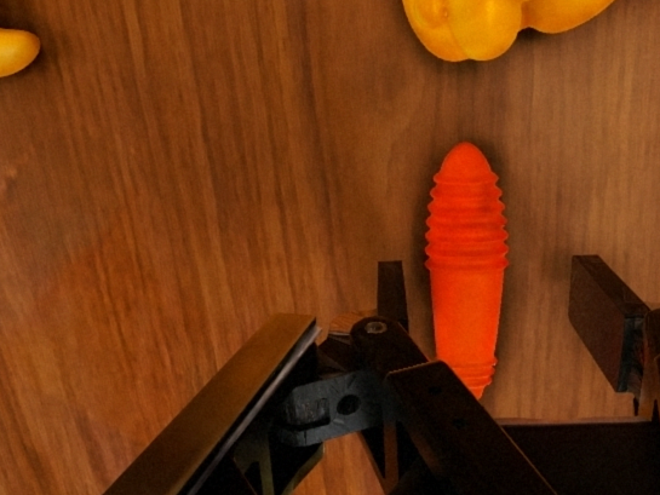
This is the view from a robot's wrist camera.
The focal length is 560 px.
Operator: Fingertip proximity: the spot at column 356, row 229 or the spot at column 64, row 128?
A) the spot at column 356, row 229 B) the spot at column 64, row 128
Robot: A
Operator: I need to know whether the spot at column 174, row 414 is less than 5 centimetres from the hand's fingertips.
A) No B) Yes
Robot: A
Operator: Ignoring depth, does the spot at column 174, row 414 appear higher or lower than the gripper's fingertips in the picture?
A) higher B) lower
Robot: B
